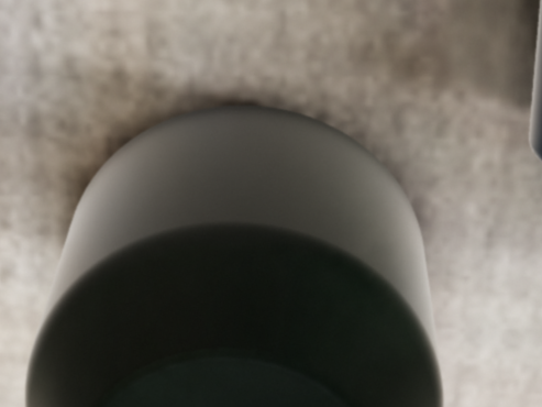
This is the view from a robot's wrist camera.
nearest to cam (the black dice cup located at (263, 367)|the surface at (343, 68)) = black dice cup located at (263, 367)
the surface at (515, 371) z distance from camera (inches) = 9.0
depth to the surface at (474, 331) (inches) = 8.8
